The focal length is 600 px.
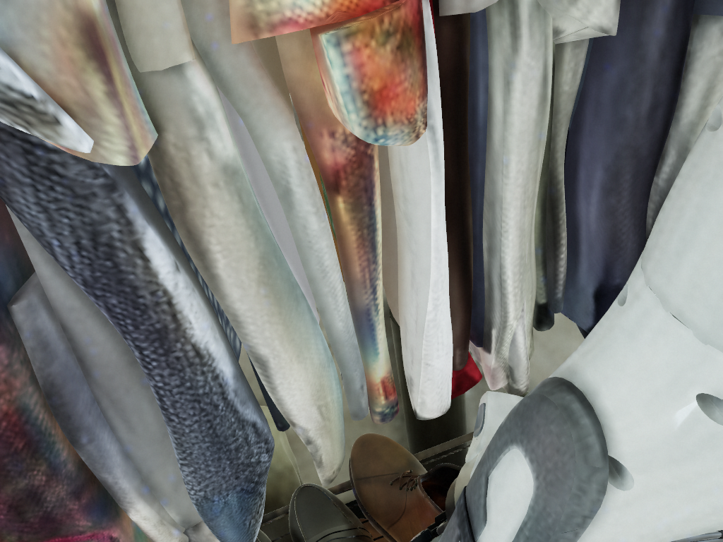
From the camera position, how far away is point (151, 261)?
1.104 feet

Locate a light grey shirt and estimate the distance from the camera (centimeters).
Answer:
(519,148), 42.6 centimeters

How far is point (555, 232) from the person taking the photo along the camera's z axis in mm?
526

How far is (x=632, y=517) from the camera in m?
0.232

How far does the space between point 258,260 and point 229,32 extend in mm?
130

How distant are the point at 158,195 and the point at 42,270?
12.8 cm

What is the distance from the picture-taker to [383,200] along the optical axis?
0.563 metres

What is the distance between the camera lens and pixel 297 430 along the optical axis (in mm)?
454

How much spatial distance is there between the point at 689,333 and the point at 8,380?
1.199 ft

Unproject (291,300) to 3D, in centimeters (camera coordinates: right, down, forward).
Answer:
(-4.6, 1.9, 39.9)

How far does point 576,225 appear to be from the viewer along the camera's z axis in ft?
1.833

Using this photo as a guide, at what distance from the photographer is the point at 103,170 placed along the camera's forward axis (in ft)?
1.004

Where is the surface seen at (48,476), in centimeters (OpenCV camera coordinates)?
(-21.1, 13.8, 40.6)

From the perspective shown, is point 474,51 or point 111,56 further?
point 474,51

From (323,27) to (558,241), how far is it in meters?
0.304

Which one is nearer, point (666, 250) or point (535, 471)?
point (666, 250)

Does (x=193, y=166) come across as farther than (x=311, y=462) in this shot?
No

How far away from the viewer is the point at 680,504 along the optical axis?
225 mm
